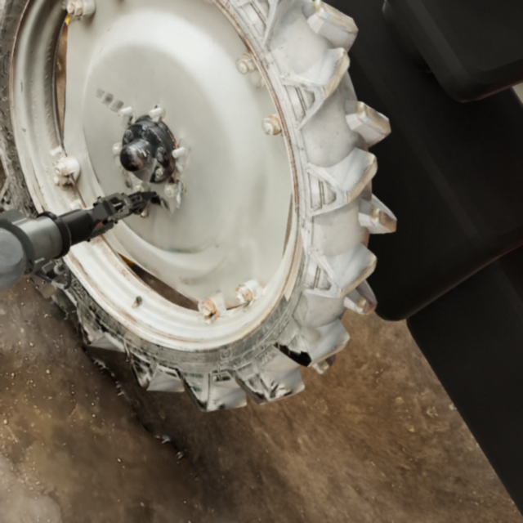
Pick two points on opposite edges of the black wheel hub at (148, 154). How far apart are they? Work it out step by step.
Physical size: about 10.1 cm
Edges: (143, 181), (155, 121)
Size in the image = sqrt((155 - 143)^2 + (181 - 121)^2) = 61 px
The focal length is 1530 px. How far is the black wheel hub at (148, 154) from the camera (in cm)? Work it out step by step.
Distance = focal length * physical size / size in the image = 1530 * 10.1 / 61 = 253.3 cm
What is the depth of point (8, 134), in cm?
263.5
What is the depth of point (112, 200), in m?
2.302
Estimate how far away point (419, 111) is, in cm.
252.8
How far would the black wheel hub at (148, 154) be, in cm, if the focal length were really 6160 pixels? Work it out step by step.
Distance = focal length * physical size / size in the image = 6160 * 10.1 / 61 = 1019.9 cm
